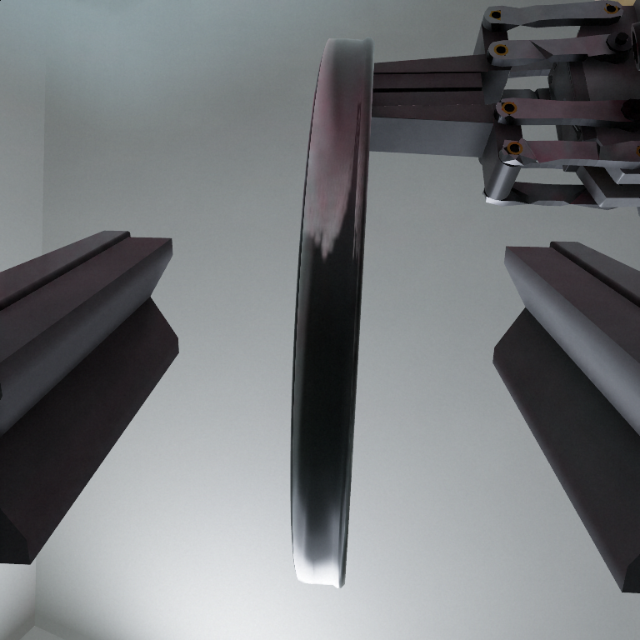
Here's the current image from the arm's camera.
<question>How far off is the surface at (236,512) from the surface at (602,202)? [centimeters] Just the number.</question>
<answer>144.3</answer>
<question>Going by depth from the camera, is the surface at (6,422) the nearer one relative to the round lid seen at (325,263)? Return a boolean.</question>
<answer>True</answer>
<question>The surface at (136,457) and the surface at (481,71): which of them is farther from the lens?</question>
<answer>surface at (136,457)</answer>
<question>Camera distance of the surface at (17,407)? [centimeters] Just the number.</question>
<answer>6.2</answer>
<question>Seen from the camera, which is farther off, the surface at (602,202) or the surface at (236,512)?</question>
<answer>surface at (236,512)</answer>
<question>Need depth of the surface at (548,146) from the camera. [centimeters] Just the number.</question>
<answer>23.8</answer>
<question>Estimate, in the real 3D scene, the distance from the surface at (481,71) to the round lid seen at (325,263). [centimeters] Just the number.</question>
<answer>16.3</answer>
